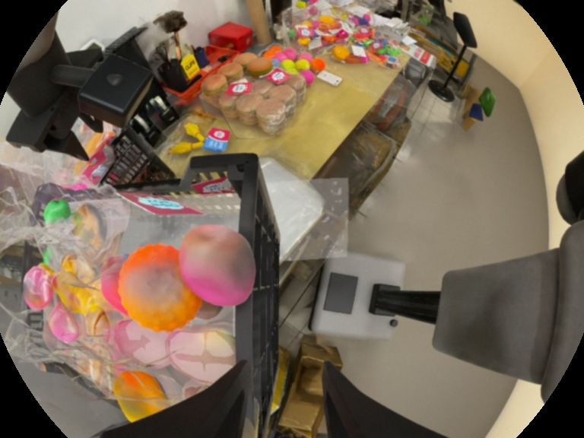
Lining the jaws up with the spot at <136, 100> requires a translation of 97 mm left and 146 mm up.
From the lens, the spot at <136, 100> is about 99 mm away.
To line the gripper up with the spot at <524, 296>, it needs to move 299 mm right.
Distance from the claw tips to the spot at <253, 304> is estimated at 90 mm.
